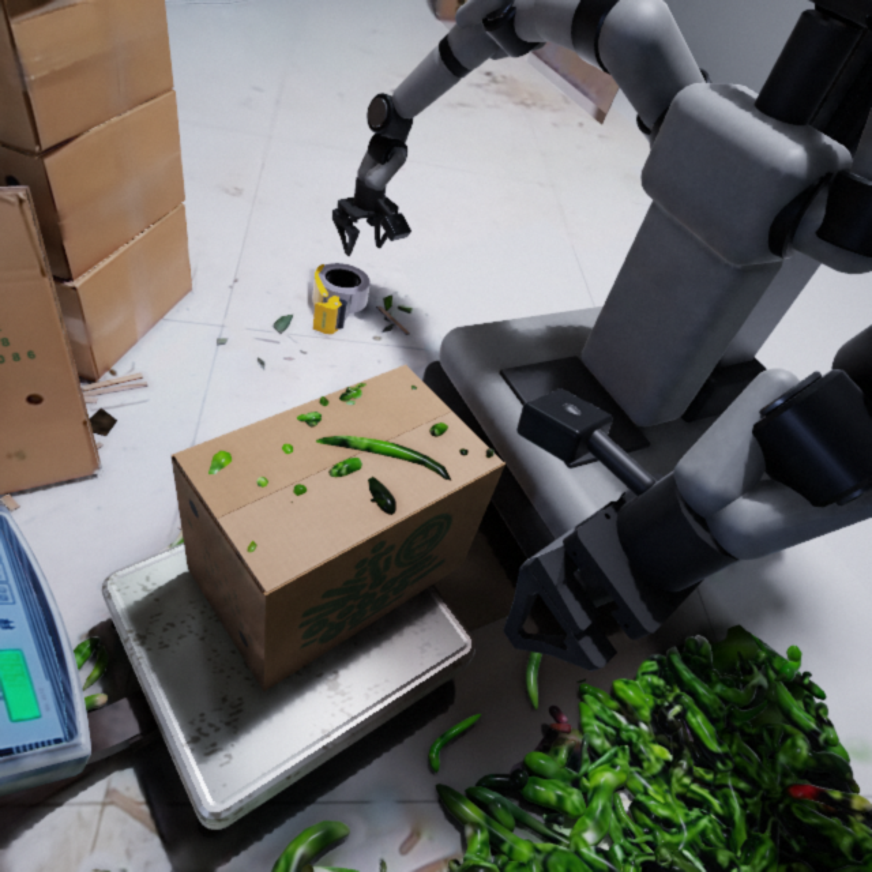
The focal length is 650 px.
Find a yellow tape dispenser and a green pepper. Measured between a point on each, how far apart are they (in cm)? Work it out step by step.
Yellow tape dispenser: at (342, 289), depth: about 128.0 cm
Green pepper: at (307, 839), depth: about 67.4 cm
Offset in the image plane: about 70.9 cm
Depth offset = 128.0 - 67.4 = 60.6 cm
Total distance = sqrt(offset in the image plane^2 + depth offset^2) = sqrt(70.9^2 + 60.6^2) = 93.3 cm
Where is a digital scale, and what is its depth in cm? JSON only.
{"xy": [147, 604], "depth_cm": 73.6}
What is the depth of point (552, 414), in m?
0.379
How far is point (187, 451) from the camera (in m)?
0.630
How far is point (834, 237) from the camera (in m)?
0.639
